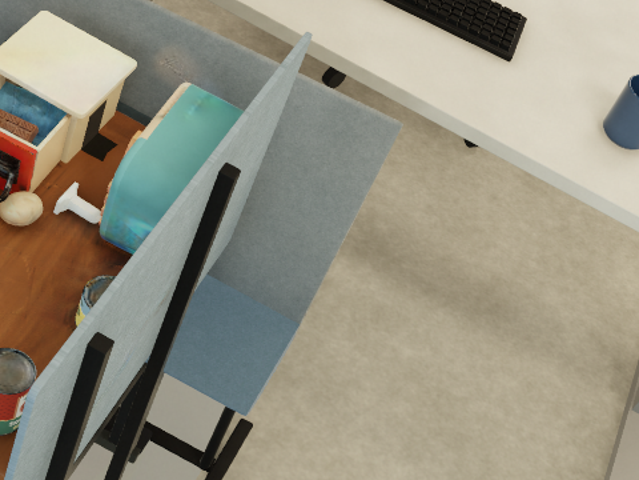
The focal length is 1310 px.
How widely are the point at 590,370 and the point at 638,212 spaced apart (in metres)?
0.85

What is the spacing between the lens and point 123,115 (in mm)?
1858

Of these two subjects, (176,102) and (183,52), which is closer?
(176,102)

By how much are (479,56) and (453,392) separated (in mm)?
768

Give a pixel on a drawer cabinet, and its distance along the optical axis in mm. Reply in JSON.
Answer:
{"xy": [29, 55], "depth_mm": 1728}

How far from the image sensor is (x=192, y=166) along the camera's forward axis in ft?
5.29

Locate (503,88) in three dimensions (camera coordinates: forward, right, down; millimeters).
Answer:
(2094, 295, -241)

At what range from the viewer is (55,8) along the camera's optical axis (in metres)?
1.85

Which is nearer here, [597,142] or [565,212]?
[597,142]

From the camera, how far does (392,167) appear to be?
9.889 ft

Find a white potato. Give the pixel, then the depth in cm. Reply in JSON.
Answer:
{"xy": [21, 202], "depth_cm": 164.3}

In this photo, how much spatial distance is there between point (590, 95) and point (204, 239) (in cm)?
86.6

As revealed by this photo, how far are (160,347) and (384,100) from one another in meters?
1.57

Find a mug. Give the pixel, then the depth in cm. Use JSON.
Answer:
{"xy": [633, 103], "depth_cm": 203.4}

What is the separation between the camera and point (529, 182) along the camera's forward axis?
3141mm

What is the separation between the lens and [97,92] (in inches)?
67.79

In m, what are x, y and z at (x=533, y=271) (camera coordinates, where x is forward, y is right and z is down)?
(2.930, 0.479, 0.070)

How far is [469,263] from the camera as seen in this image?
2.88 meters

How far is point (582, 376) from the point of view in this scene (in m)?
2.75

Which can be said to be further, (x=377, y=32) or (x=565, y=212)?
(x=565, y=212)
